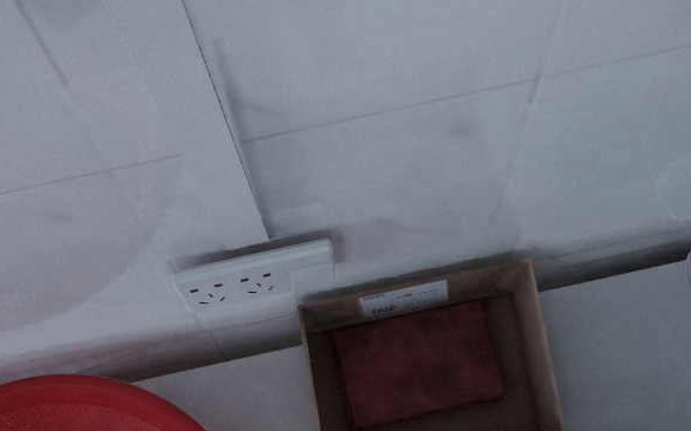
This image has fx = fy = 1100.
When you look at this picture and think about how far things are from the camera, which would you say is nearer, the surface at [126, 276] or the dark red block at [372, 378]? the surface at [126, 276]
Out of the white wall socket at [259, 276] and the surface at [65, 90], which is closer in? the surface at [65, 90]
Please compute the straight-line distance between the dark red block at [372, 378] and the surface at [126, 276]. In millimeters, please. 287 mm
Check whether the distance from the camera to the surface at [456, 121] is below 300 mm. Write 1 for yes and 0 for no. 0
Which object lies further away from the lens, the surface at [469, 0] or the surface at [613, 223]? the surface at [613, 223]
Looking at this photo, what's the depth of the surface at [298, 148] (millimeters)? 654 mm
